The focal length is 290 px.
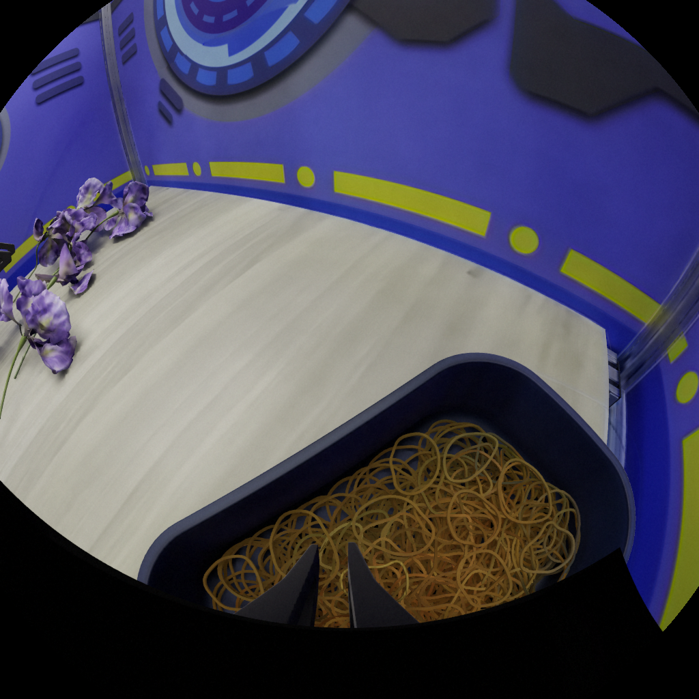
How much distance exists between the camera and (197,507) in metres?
0.161

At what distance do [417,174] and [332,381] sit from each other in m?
0.262

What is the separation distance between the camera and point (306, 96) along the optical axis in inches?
11.11

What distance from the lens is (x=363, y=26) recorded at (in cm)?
17.8

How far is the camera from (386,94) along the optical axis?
0.784 ft

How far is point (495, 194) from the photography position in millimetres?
260

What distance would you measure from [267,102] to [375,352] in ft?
1.329

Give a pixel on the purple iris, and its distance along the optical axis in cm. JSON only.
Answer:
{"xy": [48, 319], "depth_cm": 20.7}

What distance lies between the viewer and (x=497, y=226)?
285 millimetres

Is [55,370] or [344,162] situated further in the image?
[344,162]

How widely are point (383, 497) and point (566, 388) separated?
199 mm

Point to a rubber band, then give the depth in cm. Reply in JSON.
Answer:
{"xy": [528, 521], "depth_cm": 13.1}

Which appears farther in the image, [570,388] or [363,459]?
[570,388]

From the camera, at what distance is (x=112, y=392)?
8.48 inches

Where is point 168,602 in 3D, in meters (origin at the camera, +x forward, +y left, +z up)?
(0.012, 0.013, -0.018)

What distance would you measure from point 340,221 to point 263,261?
0.447 ft

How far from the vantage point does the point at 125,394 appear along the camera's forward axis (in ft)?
0.703

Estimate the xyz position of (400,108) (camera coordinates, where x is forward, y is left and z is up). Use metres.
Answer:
(0.245, -0.057, 0.271)

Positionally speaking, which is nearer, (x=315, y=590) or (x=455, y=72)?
(x=315, y=590)
